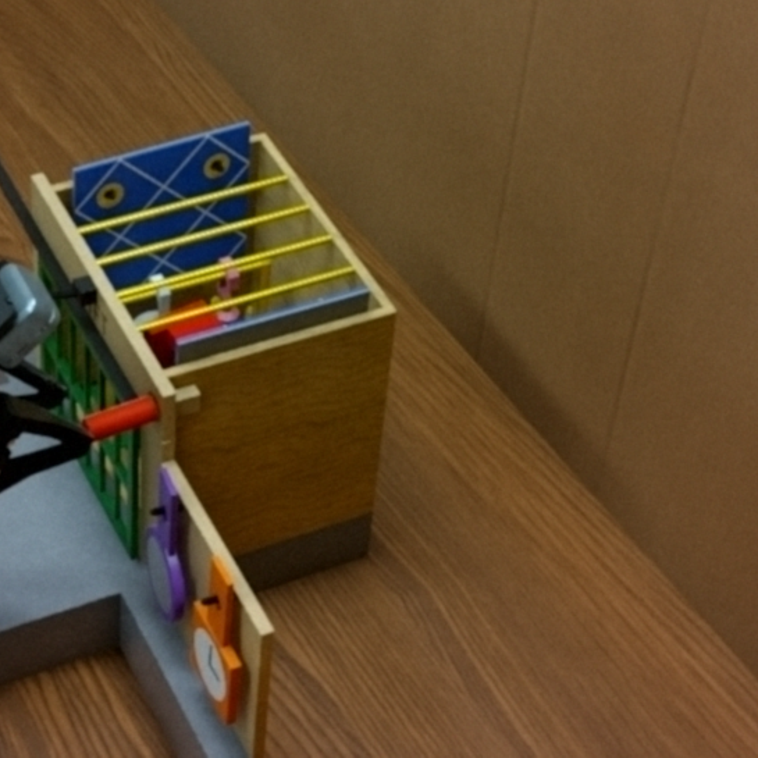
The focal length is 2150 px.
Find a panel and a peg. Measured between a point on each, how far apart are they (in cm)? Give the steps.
Panel: pixel (238, 337), depth ≈ 125.3 cm
Peg: pixel (142, 413), depth ≈ 123.8 cm
Offset in the image plane ≈ 7.0 cm
Depth offset = 125.3 − 123.8 = 1.5 cm
Distance = √(offset in the image plane² + depth offset²) = √(7.0² + 1.5²) = 7.2 cm
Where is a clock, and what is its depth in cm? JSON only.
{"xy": [210, 639], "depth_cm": 121.4}
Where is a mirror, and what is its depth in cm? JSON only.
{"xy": [155, 548], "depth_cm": 127.3}
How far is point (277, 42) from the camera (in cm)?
173.1
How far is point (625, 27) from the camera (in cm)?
130.6
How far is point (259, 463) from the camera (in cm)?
132.4
